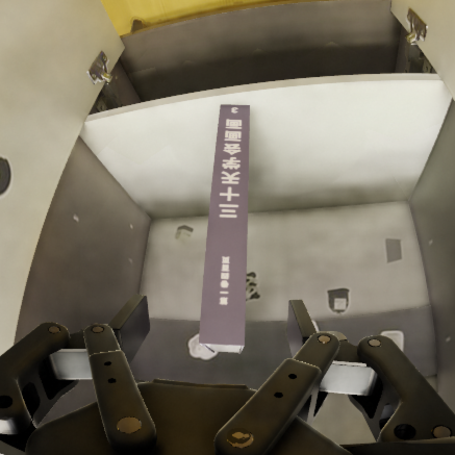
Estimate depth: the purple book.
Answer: The purple book sits about 0.225 m away.
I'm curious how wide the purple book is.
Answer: 0.036 m wide.
